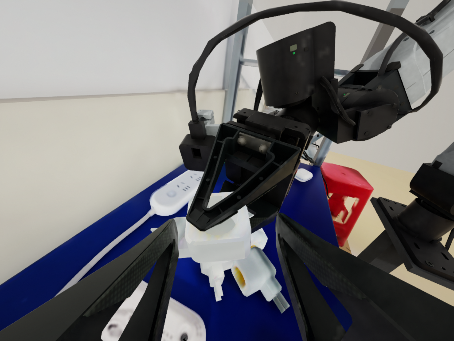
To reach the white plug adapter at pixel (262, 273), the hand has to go right.
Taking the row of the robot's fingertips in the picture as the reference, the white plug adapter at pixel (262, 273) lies below it.
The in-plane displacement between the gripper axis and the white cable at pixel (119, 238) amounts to 15.7 cm to the left and 11.9 cm down.
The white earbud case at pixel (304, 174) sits 43.5 cm from the gripper's fingertips.
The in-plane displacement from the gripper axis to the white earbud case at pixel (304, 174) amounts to 24.5 cm to the right and 13.8 cm down.
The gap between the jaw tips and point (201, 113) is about 14.1 cm.
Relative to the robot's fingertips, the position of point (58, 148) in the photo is higher.
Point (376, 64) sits 24.2 cm from the gripper's fingertips.
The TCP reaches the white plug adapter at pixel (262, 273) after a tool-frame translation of 4.8 cm to the right, 13.0 cm down and 4.5 cm forward.
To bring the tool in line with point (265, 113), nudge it right.
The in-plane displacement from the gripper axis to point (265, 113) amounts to 3.7 cm to the right and 6.0 cm up.
